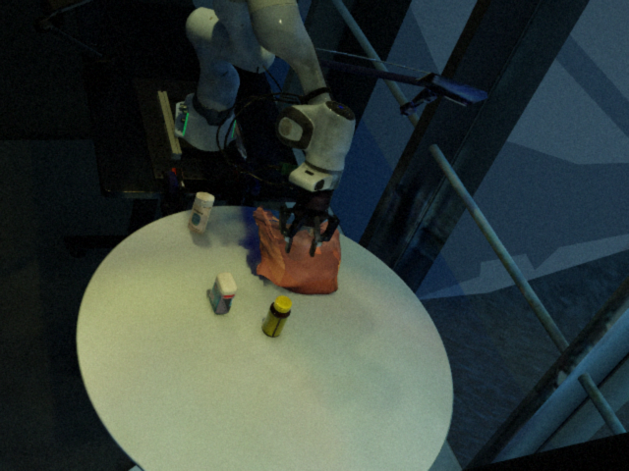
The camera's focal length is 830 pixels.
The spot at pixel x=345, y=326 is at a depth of 2.06 meters.
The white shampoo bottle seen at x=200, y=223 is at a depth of 2.10 meters.
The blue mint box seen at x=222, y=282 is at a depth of 1.91 meters.
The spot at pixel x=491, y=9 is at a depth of 2.58 meters.
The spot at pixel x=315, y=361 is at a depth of 1.96 meters.
